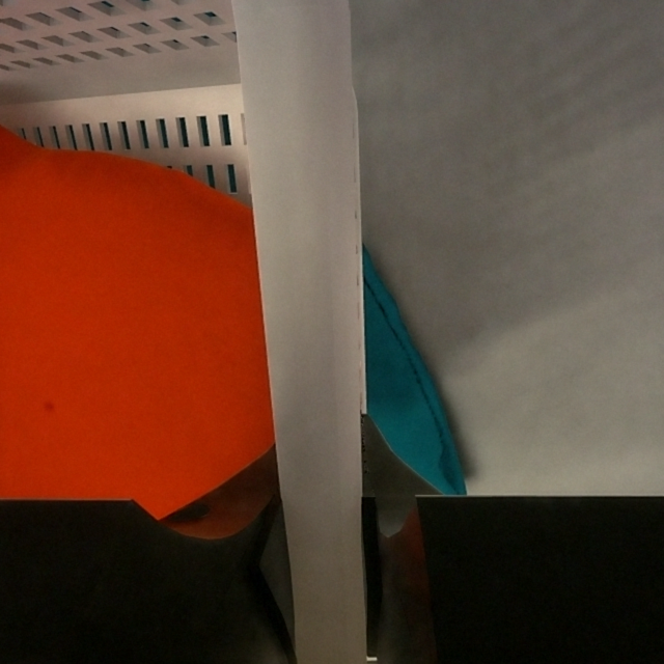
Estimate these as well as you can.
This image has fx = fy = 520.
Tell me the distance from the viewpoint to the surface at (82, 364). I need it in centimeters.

Around 17.7 centimeters.

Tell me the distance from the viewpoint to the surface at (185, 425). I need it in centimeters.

Around 16.7 centimeters.

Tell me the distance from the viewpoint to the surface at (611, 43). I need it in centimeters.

Around 18.3 centimeters.

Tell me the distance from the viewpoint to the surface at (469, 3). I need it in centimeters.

Around 19.0 centimeters.

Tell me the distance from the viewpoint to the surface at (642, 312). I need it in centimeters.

Around 22.4 centimeters.

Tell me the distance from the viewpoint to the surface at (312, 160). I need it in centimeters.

Around 6.0 centimeters.

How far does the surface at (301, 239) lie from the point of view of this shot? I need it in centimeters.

About 6.4 centimeters.

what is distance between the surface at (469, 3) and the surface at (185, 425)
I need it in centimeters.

Straight line: 18.1 centimeters.

